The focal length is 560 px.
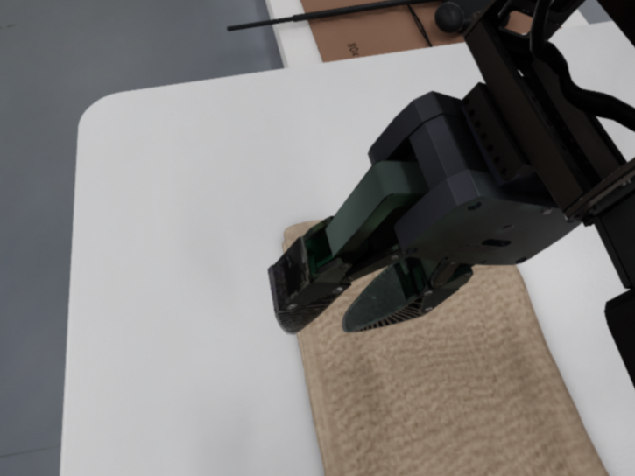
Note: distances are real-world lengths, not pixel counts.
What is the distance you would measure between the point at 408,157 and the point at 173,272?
244mm

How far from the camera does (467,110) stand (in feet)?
0.749

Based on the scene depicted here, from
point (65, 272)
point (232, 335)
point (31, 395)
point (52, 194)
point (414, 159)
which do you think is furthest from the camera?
point (52, 194)

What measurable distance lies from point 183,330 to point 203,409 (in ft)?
0.192

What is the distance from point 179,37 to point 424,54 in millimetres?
1350

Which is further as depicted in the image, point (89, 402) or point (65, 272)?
point (65, 272)

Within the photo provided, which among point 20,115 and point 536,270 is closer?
point 536,270

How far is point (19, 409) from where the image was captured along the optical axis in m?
1.163

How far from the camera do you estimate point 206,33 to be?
1.713 meters

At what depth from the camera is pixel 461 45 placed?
556 millimetres

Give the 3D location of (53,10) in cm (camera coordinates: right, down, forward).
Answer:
(-85.7, -73.9, 178.7)

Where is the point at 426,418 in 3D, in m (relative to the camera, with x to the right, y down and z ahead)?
(0.070, 0.116, 0.372)

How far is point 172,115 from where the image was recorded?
51.1 centimetres

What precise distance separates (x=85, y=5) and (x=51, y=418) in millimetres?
1311

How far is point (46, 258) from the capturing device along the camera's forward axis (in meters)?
1.333

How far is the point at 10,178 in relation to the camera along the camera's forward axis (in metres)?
1.452

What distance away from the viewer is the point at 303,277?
0.903 ft

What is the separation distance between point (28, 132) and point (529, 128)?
1.605 m

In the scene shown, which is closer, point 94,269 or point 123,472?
point 123,472

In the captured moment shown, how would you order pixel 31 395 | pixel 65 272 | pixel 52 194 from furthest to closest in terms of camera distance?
pixel 52 194 > pixel 65 272 > pixel 31 395

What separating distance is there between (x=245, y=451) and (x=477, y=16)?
28.8 cm

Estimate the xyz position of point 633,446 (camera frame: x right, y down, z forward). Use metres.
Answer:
(0.200, 0.132, 0.366)

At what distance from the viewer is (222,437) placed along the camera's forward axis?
1.218 ft
